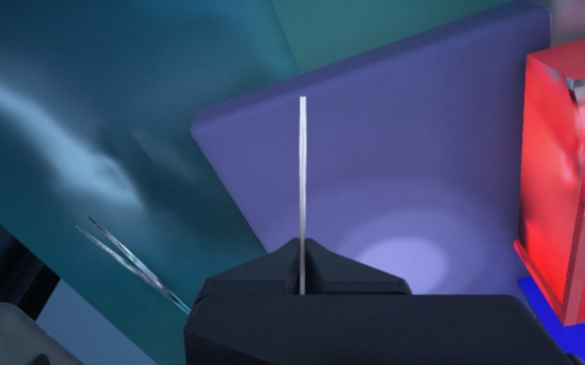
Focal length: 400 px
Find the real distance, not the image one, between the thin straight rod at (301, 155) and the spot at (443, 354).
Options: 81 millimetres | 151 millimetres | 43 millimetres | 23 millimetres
81 millimetres
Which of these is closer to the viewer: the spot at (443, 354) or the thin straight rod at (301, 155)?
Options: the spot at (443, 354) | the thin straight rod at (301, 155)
the spot at (443, 354)
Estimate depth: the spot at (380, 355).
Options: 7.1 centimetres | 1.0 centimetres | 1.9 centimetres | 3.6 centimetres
7.1 centimetres
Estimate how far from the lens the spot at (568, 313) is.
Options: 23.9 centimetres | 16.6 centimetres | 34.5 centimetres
23.9 centimetres
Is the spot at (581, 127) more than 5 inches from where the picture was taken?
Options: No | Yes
Yes
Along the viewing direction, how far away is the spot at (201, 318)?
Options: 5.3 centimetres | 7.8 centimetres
7.8 centimetres
